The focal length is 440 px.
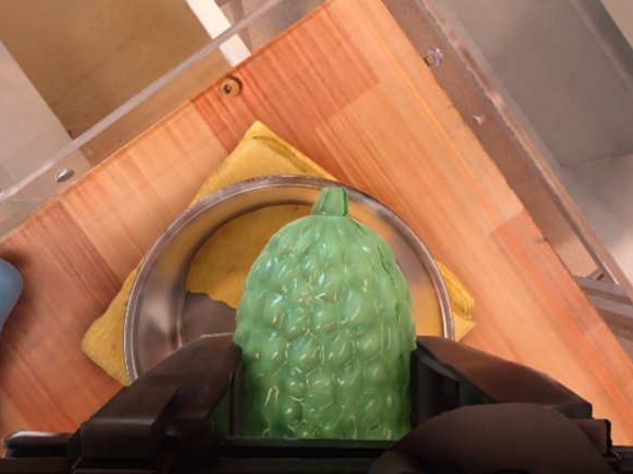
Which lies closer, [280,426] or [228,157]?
[280,426]

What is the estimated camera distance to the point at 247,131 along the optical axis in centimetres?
15.7

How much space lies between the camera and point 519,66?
0.444m

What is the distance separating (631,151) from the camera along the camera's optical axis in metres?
0.391

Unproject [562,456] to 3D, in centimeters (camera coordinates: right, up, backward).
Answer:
(2.8, -2.5, -5.2)

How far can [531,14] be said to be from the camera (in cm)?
38.8

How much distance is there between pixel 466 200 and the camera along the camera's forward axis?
0.540ft

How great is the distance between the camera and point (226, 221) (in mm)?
153

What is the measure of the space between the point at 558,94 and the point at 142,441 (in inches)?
18.48

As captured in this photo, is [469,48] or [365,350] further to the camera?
[469,48]

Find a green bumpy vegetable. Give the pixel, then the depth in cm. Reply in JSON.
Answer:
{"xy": [300, 296], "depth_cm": 8.4}

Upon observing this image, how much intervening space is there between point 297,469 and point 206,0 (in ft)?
0.779

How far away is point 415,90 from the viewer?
0.162m

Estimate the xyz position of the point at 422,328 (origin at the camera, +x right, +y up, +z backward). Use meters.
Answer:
(0.035, -0.030, -0.149)

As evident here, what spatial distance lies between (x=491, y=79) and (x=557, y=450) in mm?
504

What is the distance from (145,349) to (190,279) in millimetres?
30

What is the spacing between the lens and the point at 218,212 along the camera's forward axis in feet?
0.448

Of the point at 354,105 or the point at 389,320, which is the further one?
the point at 354,105
